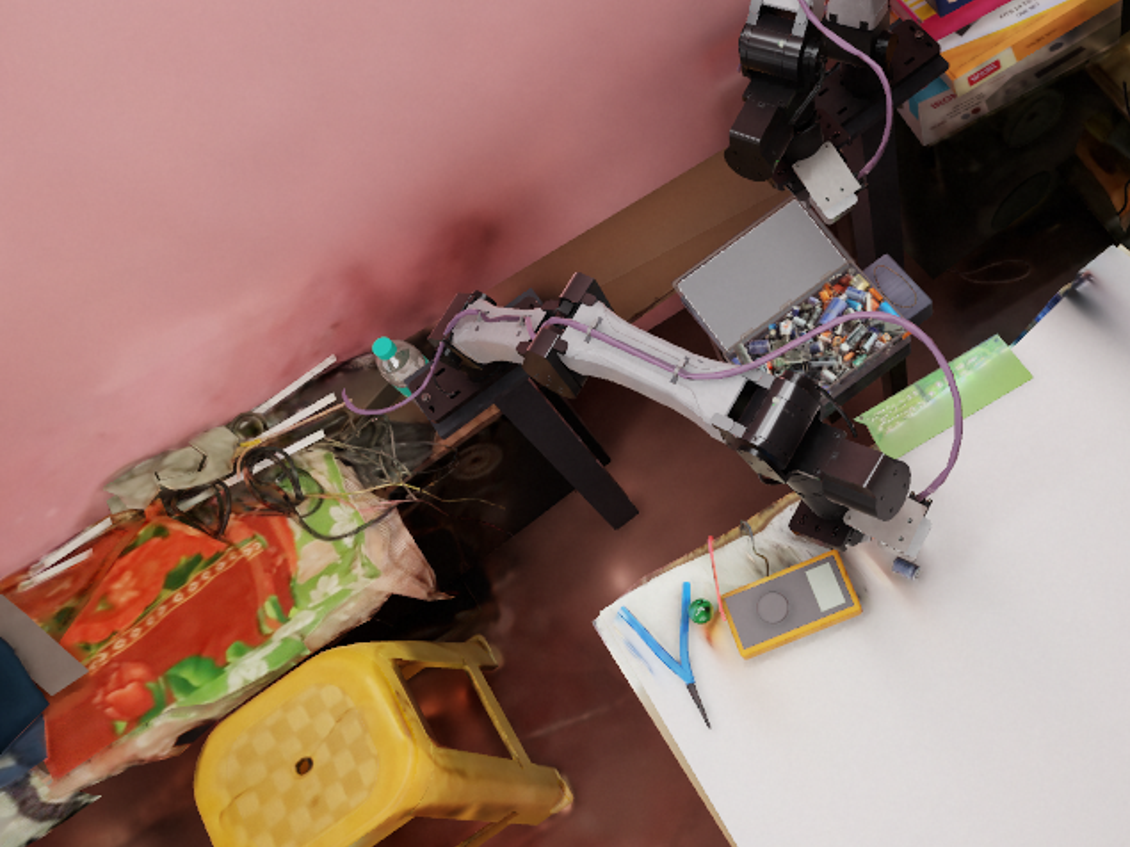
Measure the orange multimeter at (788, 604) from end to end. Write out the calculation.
Actual size ≈ 13.5 cm
Edge pixels: (729, 628), (850, 580)
Apparent size = sqrt((850 - 729)^2 + (628 - 580)^2) = 130 px
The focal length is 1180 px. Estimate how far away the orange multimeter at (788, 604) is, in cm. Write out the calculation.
Depth = focal length * actual size / apparent size = 1180 * 13.5 / 130 = 122.5 cm
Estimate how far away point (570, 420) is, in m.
2.012
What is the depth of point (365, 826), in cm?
165.1
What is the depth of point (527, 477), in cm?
208.0
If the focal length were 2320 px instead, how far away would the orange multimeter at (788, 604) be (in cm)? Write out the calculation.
Depth = focal length * actual size / apparent size = 2320 * 13.5 / 130 = 240.9 cm
